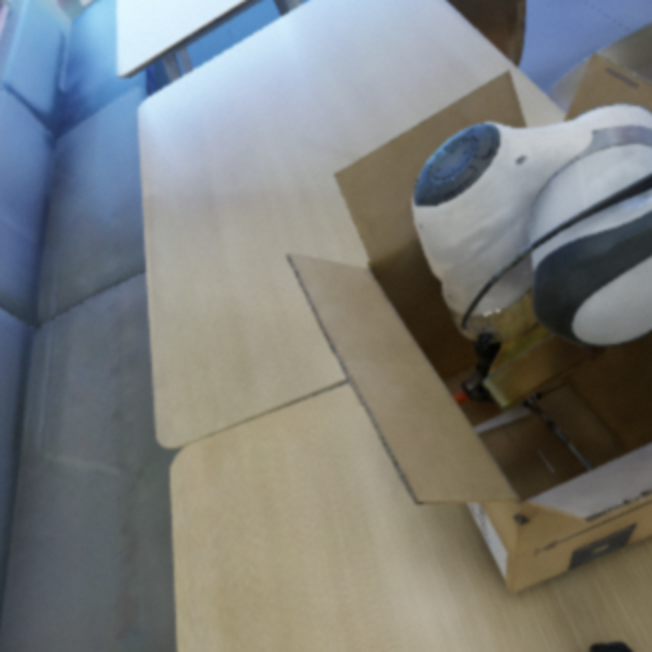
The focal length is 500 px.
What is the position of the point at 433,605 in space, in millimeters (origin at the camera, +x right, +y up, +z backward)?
(138, -360, -569)

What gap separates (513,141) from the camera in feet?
1.458

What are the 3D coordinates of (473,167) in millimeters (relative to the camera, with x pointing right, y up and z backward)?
(103, 93, -439)

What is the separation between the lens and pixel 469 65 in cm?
141.2

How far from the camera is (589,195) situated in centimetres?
41.2

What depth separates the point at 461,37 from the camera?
1.509 meters

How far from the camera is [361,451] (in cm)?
76.6

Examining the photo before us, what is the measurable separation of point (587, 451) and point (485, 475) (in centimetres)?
34.6

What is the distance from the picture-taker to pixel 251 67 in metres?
1.860

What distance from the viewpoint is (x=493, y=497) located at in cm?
37.3

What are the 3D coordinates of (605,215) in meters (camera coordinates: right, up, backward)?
(0.178, 0.052, -0.392)

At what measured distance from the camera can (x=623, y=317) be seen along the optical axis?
0.383 metres

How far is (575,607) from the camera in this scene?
531 mm

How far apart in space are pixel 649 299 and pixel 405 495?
16.48 inches
